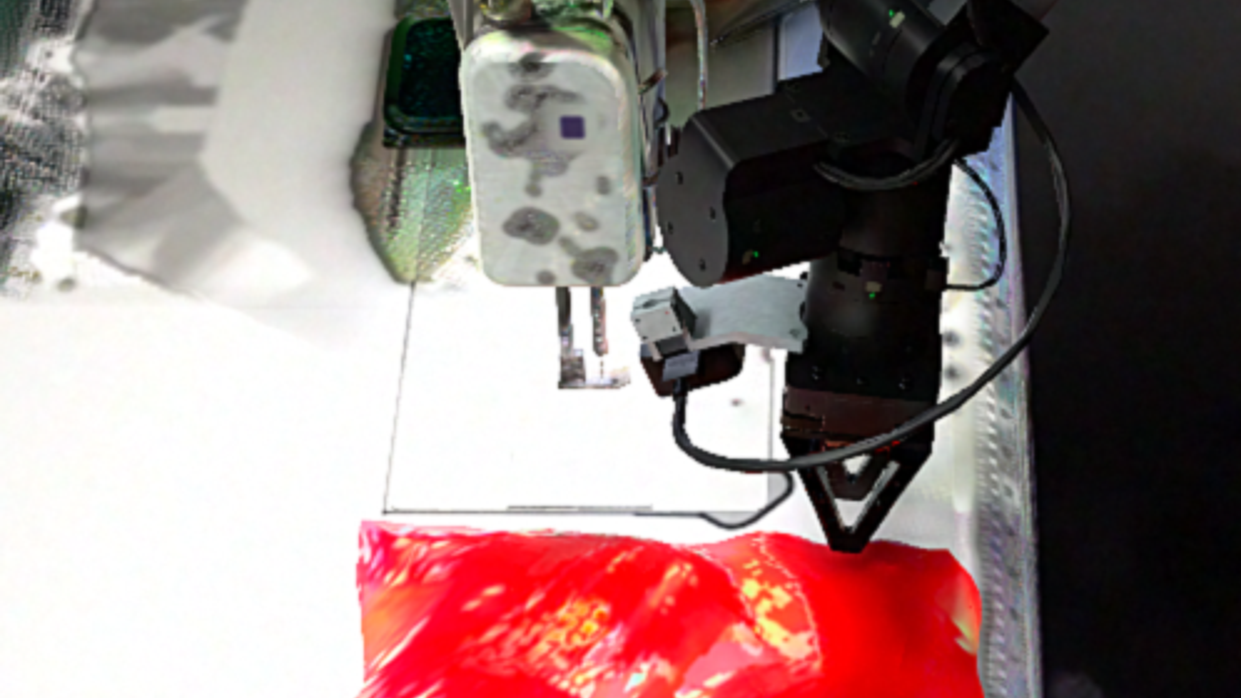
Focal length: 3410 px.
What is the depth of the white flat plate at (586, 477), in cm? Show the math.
Real size: about 6.8 cm
Edge pixels: (511, 469), (655, 469)
Size in pixels = 655 - 511 = 144 px
Depth = focal length * real size / size in pixels = 3410 * 6.8 / 144 = 161.0 cm
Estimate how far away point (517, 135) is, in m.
1.480
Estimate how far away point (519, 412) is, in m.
1.630
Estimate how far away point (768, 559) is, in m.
1.545
